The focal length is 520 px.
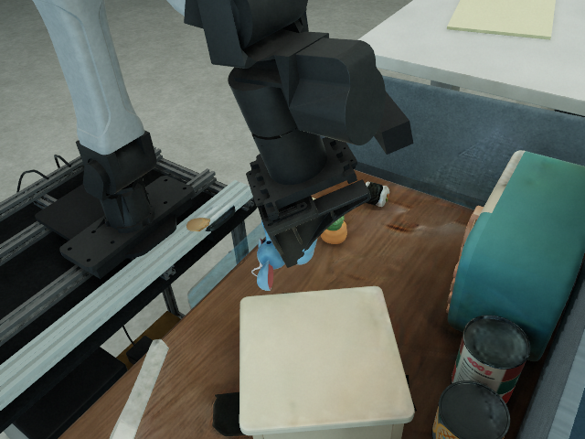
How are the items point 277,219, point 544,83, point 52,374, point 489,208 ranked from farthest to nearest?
point 544,83, point 52,374, point 489,208, point 277,219

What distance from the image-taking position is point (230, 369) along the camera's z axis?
23.36 inches

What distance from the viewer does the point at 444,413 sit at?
48.6 cm

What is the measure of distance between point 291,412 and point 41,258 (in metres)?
0.52

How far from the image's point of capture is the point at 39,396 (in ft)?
2.01

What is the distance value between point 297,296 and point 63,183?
588 mm

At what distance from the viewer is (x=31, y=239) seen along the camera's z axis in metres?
0.78

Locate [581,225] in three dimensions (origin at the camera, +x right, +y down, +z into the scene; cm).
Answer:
(29.3, 0.6, 52.7)

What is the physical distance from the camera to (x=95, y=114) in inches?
23.12

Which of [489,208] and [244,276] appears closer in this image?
[489,208]

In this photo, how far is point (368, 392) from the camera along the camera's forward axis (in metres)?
0.45

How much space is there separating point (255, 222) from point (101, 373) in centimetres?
101.4

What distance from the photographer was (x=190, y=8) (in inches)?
15.26

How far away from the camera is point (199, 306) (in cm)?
66.5

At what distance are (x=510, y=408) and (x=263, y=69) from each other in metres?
0.42

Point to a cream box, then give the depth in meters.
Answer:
(323, 352), 0.486 meters

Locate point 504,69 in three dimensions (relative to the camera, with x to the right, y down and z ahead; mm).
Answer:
(398, -281, 979)

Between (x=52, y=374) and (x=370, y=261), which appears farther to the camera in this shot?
(x=370, y=261)
